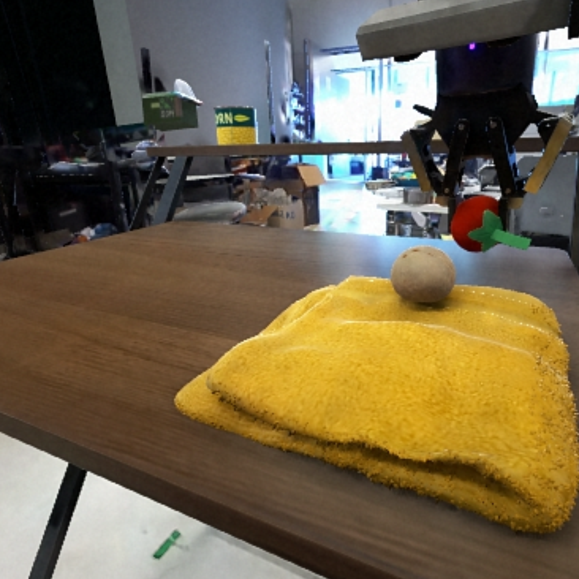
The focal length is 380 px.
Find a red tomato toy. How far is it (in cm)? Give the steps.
Pixel: (475, 225)
Opposite edges: (491, 196), (491, 247)
Apparent size = 247 − 196 = 51 px
Physical size ≈ 4.7 cm
Distance from the camera = focal length × physical size / apparent size = 380 × 4.7 / 51 = 35.0 cm
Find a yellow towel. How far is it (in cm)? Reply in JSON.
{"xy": [459, 408], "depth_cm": 16.4}
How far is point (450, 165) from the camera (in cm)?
33.9
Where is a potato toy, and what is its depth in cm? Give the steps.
Pixel: (413, 269)
Opposite edges: (391, 273), (455, 273)
Apparent size = 455 − 391 = 64 px
Physical size ≈ 4.1 cm
Distance from the camera = focal length × physical size / apparent size = 380 × 4.1 / 64 = 24.3 cm
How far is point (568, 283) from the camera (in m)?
0.354
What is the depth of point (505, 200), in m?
0.335
